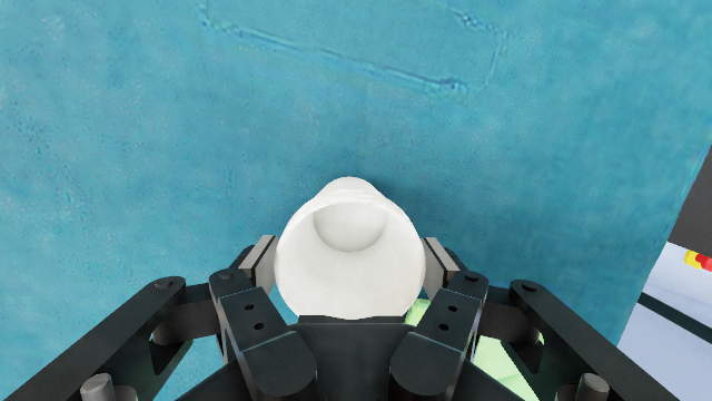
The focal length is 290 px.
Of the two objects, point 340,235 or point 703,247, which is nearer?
point 340,235

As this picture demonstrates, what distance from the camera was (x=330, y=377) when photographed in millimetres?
66

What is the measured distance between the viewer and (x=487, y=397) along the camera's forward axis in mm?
62

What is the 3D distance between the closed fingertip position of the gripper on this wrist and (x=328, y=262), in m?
0.047

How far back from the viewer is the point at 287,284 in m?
0.143

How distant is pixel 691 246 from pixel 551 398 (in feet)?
1.379

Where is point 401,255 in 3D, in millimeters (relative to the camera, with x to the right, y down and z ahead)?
(26, 32, 169)

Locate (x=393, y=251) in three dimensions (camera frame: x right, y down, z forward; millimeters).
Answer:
(23, 32, 183)

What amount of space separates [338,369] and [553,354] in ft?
0.198

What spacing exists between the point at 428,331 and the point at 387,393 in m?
0.018

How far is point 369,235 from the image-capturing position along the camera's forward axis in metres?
0.212

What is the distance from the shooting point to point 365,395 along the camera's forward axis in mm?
61

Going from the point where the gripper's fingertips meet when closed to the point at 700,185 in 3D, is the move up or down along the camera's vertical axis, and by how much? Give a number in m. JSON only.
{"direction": "up", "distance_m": 0.045}

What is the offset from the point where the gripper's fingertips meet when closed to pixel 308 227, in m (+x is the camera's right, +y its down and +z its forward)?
(-0.028, -0.009, 0.042)

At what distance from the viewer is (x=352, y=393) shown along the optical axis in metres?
0.062

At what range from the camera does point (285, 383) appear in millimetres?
54

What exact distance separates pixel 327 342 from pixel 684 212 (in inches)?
19.24

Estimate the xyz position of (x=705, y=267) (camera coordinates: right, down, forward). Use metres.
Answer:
(0.741, 0.142, 0.621)

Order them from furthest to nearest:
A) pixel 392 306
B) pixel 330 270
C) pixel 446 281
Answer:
pixel 330 270 → pixel 392 306 → pixel 446 281

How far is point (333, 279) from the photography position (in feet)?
0.598

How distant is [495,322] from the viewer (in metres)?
0.103

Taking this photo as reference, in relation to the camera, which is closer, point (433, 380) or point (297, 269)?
point (433, 380)

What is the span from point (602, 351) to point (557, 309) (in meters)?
0.017

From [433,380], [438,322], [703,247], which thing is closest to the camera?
[433,380]

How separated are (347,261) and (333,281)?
0.087 feet

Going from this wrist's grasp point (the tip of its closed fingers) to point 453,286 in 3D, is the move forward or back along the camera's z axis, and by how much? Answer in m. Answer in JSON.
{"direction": "back", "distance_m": 0.052}

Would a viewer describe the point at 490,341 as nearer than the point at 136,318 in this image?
No
